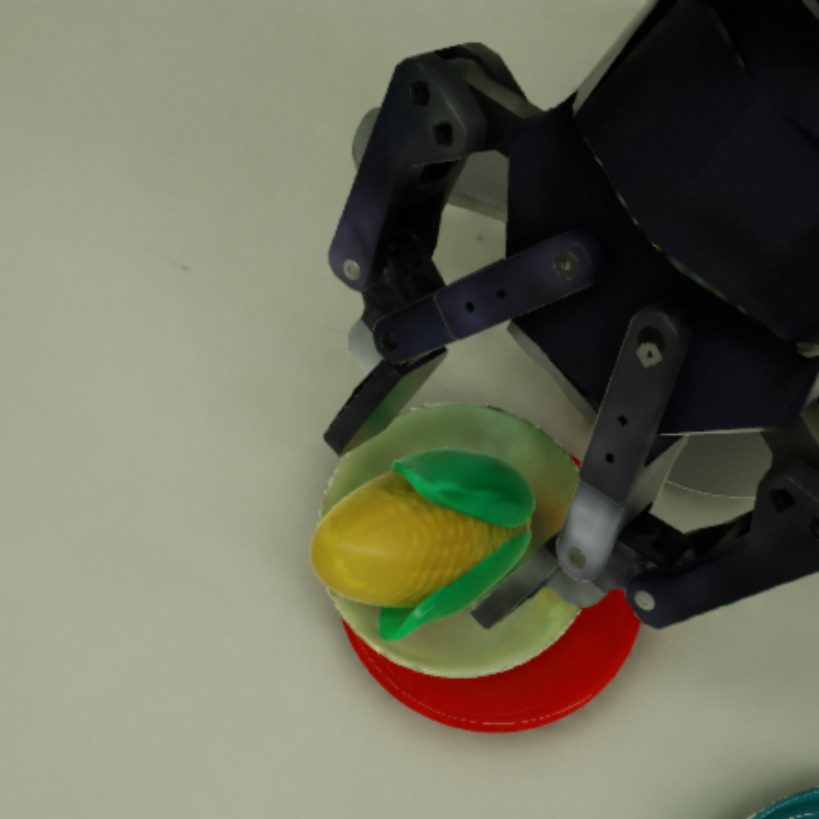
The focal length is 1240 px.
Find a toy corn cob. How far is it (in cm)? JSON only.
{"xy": [436, 512], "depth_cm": 34.2}
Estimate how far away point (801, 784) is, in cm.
37.5
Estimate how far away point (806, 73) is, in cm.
19.2
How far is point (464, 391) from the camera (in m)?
0.416
